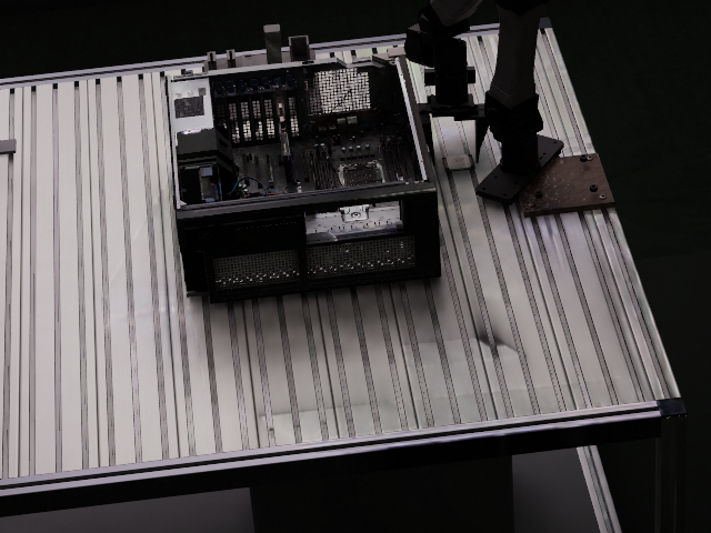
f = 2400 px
estimated depth of the open computer case at <340, 174> = 4.13 m
greater camera distance (pixel <670, 347>, pixel <270, 202>) = pixel <670, 347>
nearer the camera, pixel <166, 157> or pixel <630, 194> = pixel <166, 157>
farther object (pixel <641, 473> | pixel <513, 92>) = pixel <641, 473>
camera range to pixel <168, 394> = 3.71 m
